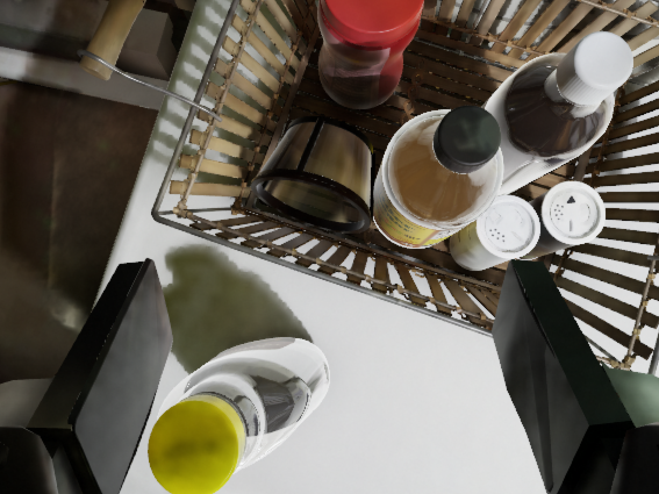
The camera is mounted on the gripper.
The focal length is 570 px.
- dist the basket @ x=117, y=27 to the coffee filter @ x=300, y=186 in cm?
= 17.1
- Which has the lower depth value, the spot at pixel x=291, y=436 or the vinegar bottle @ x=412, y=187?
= vinegar bottle @ x=412, y=187
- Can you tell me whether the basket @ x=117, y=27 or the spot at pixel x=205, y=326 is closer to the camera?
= basket @ x=117, y=27
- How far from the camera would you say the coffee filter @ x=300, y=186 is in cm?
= 44.6
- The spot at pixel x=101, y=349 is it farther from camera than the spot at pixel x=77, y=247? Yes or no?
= No
